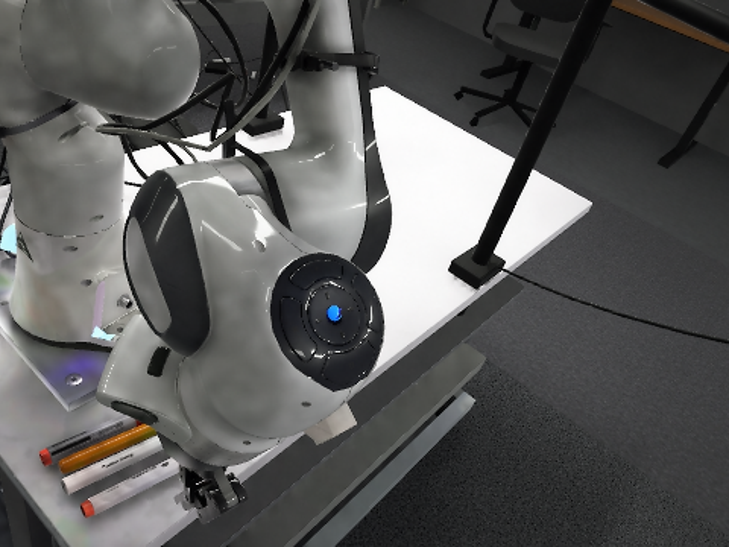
### The white marker seen at [135, 455] from the orange cylinder seen at [78, 462], distance?
5.5 centimeters

### Is pixel [189, 190] or the orange cylinder seen at [78, 462] the nearer one?
pixel [189, 190]

### Note to self: check how much farther pixel [494, 360] is from the camera than pixel [12, 228].
135.0 centimeters

### What's the camera's distance to the white marker seen at [135, 455]?
62.6 centimeters

### Does pixel [75, 91] appear deeper in the image than pixel [517, 359]?
no

### How far away from the viewer does pixel [632, 374] sit?
218.8 centimeters

### I want to know how far pixel [503, 496] is from the camera.
165.0 centimeters

### If you measured straight from pixel [517, 359] to pixel [632, 374] with a ruler, what would you get?
43.3 centimeters

